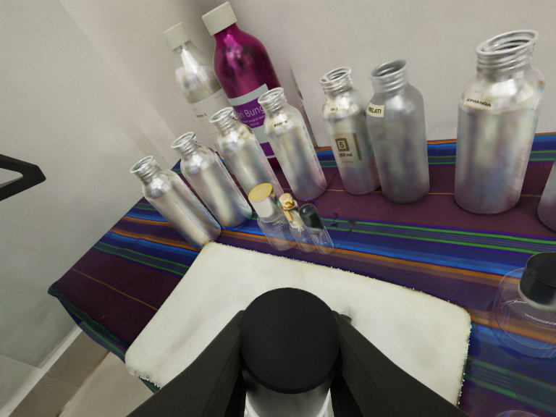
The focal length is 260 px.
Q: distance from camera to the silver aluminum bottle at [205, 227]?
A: 399 mm
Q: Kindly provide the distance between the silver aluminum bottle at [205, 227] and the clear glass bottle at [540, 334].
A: 363 mm
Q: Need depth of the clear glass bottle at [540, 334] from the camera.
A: 157 mm
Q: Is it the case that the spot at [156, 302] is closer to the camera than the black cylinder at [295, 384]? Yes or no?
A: no
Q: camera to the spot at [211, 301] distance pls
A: 321 mm
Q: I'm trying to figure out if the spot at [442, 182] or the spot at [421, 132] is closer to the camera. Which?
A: the spot at [421, 132]
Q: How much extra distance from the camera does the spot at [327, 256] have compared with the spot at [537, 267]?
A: 160 mm
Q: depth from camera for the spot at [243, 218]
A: 410 mm
